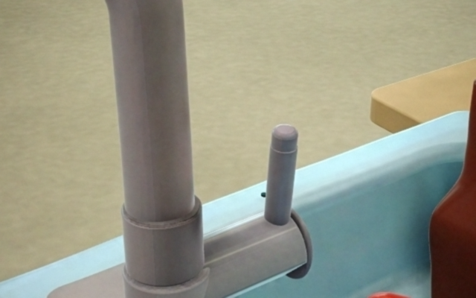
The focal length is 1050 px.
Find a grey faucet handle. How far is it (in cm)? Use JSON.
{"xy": [278, 199], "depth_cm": 32.4}
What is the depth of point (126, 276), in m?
0.310
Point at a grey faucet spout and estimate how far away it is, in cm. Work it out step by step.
Pixel: (151, 58)
Opposite edges: (119, 144), (190, 139)
Apparent span = √((190 − 119)² + (144 − 139)²) = 71 px
Actual span ≈ 2.0 cm
Distance = focal length × actual span / apparent span = 1050 × 2.0 / 71 = 29.6 cm
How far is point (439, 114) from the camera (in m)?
0.783
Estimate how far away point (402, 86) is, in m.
0.829
